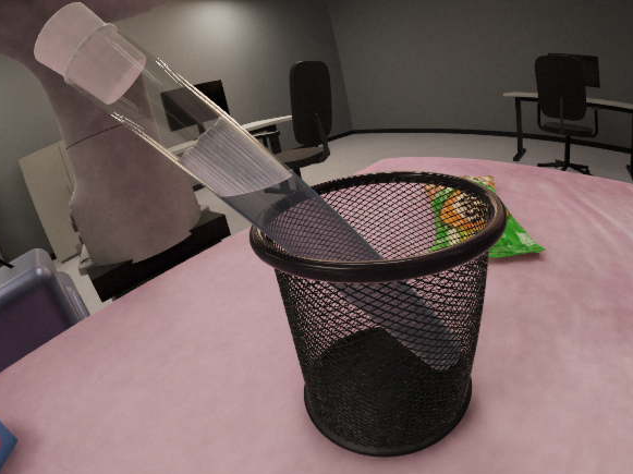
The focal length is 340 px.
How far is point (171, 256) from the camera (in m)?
0.357
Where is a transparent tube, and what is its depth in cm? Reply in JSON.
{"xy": [118, 57], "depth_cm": 6.3}
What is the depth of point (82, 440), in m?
0.156
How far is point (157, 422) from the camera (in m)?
0.164
